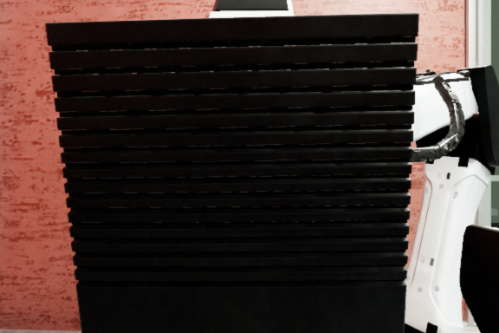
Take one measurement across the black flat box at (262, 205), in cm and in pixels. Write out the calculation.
Actual span ≈ 6.7 cm
Opposite edges: (66, 205), (408, 205)
Apparent span = 408 − 66 = 342 px
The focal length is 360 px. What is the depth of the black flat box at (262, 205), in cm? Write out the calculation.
Depth = focal length × actual span / apparent span = 360 × 6.7 / 342 = 7.1 cm
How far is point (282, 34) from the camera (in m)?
0.063
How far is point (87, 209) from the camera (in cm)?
7.2
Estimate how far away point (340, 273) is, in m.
0.071
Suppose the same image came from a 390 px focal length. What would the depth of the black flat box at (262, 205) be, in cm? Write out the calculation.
Depth = focal length × actual span / apparent span = 390 × 6.7 / 342 = 7.6 cm
